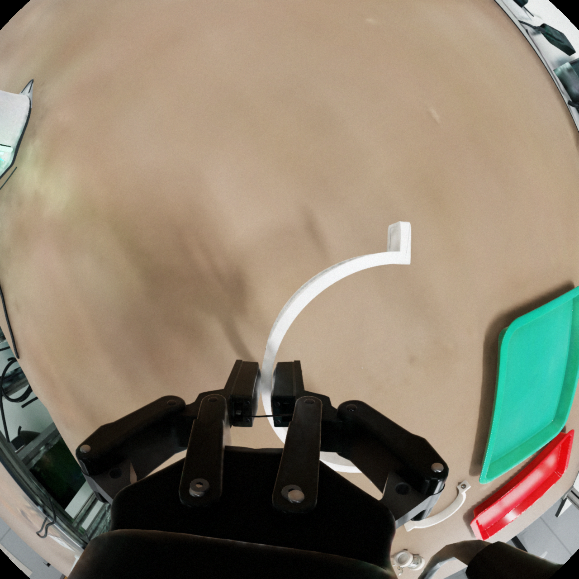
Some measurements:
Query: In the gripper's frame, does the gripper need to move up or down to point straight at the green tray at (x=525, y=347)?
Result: down
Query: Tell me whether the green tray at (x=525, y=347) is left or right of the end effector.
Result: right
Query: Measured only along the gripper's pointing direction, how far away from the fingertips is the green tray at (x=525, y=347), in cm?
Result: 11.5
